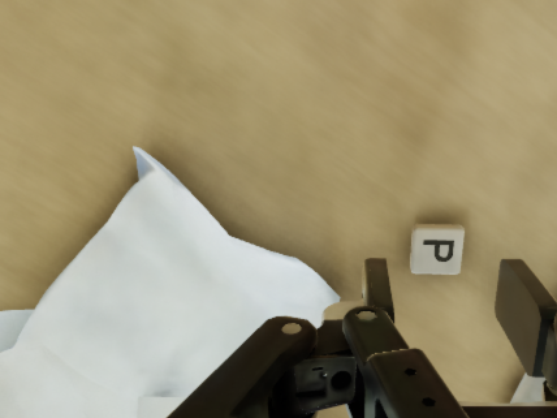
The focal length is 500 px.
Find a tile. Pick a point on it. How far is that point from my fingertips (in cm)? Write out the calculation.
Where the fingertips would meet: at (440, 282), depth ≈ 17.0 cm
Tile: at (434, 242), depth ≈ 18.3 cm
Ahead = object depth - fingertip depth = 18.3 - 17.0 = 1.3 cm
Right of the fingertips ≈ 0.0 cm
Down from the fingertips ≈ -1.4 cm
Straight-line distance = sqrt(ahead^2 + right^2 + down^2) = sqrt(1.3^2 + 0.0^2 + (-1.4)^2) = 1.9 cm
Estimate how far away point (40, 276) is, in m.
0.194
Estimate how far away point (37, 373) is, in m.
0.169
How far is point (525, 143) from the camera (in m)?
0.175
